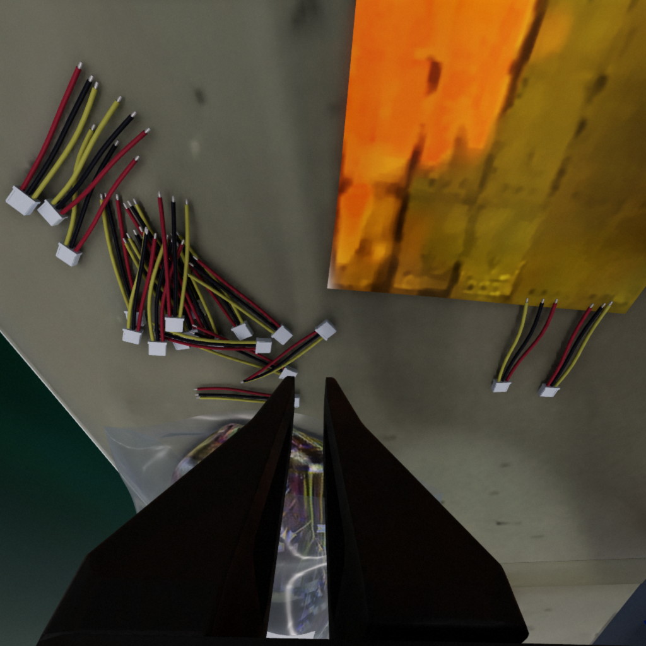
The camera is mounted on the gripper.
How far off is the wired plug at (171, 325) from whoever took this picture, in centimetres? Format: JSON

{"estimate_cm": 12.3}

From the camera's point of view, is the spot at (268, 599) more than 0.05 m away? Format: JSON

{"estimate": true}

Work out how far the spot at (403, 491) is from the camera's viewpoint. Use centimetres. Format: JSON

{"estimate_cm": 5.6}

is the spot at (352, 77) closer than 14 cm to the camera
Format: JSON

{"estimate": true}

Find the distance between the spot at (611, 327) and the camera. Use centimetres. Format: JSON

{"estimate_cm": 13.3}

